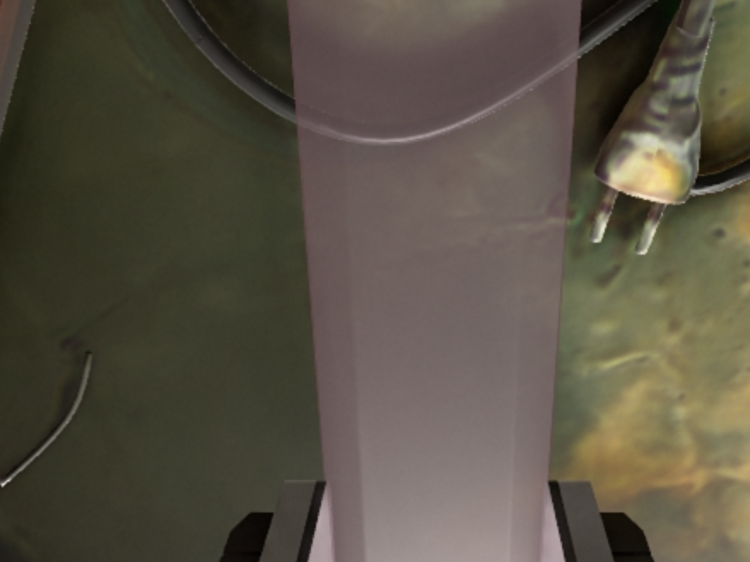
Operator: Along the approach vector, what's the offset from the TCP to the black power cable at (176, 0)? Use meters. Just the number.
Robot: 0.129
Operator: Left/right offset of the black power cable at (176, 0) with respect to the end effector? Use meters. Just the number. Use signs: + is left.
Robot: +0.065
